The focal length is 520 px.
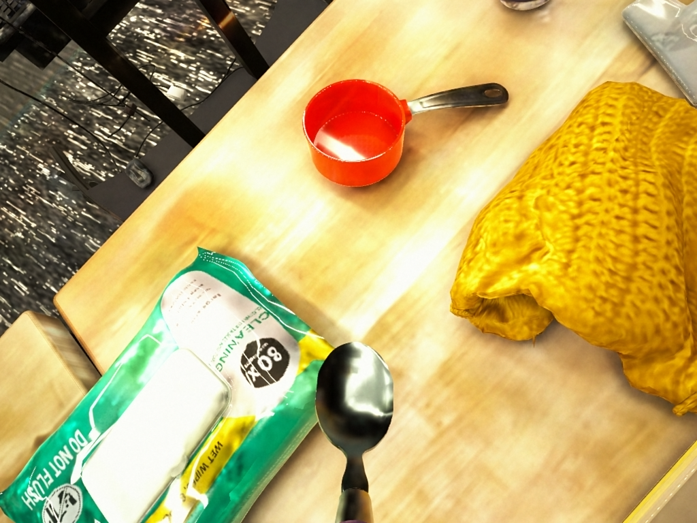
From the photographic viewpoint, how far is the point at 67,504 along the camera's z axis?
341 mm

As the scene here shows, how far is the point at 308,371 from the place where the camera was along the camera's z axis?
325 millimetres

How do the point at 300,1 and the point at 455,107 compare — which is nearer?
the point at 455,107

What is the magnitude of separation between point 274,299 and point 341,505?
0.21 meters

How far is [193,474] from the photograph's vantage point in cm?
31.8

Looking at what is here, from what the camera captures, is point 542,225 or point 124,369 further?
point 124,369

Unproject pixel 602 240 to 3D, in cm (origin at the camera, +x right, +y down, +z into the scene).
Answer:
(12.7, -1.0, 26.0)

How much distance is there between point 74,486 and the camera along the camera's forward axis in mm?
344

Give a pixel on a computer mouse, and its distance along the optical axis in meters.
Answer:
[141, 173], 1.437 meters

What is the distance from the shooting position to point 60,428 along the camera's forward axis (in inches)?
14.54

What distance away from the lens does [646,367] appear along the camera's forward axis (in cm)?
27.8

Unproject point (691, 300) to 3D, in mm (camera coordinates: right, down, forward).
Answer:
(189, 22, 287)

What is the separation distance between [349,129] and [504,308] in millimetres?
182

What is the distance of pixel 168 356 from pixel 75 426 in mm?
81

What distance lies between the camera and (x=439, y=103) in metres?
0.37

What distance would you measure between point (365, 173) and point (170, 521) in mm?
254

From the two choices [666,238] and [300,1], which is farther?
[300,1]

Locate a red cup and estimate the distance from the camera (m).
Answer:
(345, 148), 0.397 m

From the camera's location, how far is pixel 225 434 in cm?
31.8

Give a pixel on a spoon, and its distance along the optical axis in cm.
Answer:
(343, 417), 20.9 cm
